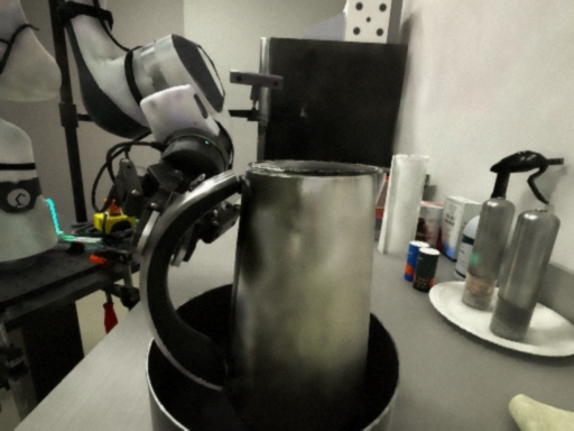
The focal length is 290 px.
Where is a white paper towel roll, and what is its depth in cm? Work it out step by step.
Location: (400, 201)
Edges: (394, 255), (411, 155)
Span in pixels = sqrt((411 - 394)**2 + (255 - 155)**2) = 101 px
True span ~ 27.9 cm
Distance = focal length * true span / span in pixels = 290 * 27.9 / 101 = 80.1 cm
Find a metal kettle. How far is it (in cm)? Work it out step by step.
Location: (299, 296)
Edges: (139, 280), (370, 304)
Span in pixels = sqrt((370 - 139)**2 + (304 - 280)**2) = 232 px
True span ~ 19.0 cm
Distance = focal length * true span / span in pixels = 290 * 19.0 / 232 = 23.8 cm
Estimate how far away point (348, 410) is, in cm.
25.4
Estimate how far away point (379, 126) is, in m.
1.43
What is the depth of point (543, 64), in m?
0.62
